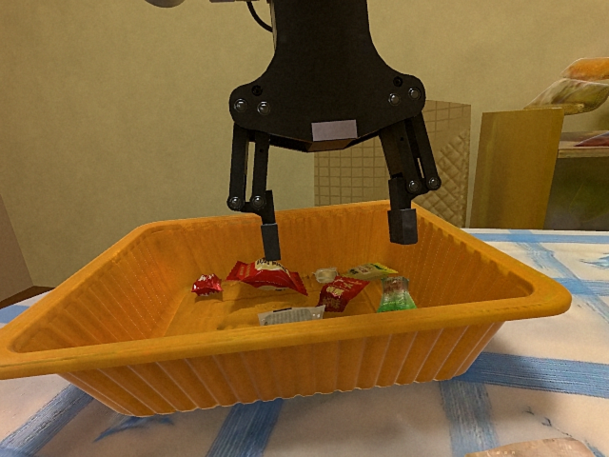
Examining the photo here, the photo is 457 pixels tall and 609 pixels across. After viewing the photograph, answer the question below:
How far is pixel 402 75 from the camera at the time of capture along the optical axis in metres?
0.15

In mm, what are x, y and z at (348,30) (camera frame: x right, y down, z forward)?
(20, -89, 145)

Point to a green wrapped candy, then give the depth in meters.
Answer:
(393, 300), 0.252 meters

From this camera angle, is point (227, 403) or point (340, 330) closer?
point (340, 330)

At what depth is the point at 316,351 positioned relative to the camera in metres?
0.16

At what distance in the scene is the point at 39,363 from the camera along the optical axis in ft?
0.42

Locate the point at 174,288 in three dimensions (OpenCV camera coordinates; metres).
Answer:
(-0.124, 0.058, 0.309)

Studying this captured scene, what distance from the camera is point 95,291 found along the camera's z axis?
8.37 inches

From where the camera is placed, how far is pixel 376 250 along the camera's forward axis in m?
0.34

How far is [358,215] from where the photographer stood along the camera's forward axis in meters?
0.34

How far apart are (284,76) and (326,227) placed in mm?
205

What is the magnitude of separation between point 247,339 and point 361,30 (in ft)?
0.47

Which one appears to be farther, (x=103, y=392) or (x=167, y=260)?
(x=167, y=260)

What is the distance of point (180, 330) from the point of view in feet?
0.84

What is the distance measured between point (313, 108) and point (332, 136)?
0.01 metres

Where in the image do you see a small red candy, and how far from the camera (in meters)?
(202, 286), 0.297 meters

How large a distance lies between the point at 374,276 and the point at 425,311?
167 millimetres

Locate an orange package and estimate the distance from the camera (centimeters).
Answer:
(582, 68), 85.8 centimeters

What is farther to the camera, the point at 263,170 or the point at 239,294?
the point at 239,294

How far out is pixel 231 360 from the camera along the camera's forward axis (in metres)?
0.16
